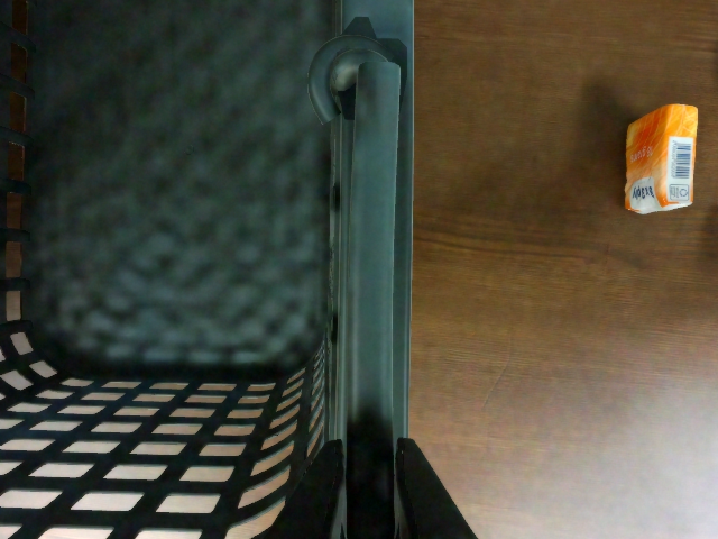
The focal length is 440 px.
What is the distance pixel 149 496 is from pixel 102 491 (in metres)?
0.023

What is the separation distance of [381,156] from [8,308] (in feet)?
1.378

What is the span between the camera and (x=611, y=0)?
1.219 feet

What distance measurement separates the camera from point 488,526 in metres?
0.373

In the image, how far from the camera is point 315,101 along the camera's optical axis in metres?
0.102

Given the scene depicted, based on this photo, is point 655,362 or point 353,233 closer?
point 353,233

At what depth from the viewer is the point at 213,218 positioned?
13.68 inches

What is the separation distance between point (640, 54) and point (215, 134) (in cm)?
35.6

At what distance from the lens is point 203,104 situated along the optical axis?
348 millimetres

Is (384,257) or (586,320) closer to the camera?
(384,257)

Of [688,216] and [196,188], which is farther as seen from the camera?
[688,216]

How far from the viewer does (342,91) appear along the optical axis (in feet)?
0.339

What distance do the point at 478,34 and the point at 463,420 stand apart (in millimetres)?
325

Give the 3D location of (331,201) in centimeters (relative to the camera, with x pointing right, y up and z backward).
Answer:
(-0.7, 1.8, -12.0)

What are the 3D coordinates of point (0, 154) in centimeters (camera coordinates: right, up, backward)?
(-25.2, 8.1, -31.1)

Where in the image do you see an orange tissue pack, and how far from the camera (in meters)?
(665, 186), 0.320 meters

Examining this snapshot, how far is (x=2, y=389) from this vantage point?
11.32 inches

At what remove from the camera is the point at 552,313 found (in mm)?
372

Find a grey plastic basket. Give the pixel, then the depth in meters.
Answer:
[149,210], 0.348 meters
